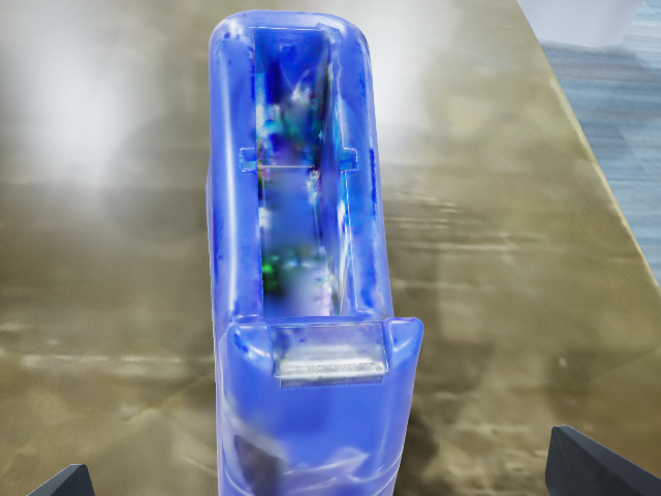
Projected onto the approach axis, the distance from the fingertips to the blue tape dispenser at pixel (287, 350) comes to four centimetres.
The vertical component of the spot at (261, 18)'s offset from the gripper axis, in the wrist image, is eight centimetres up.
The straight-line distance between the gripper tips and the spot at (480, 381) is sixteen centimetres.
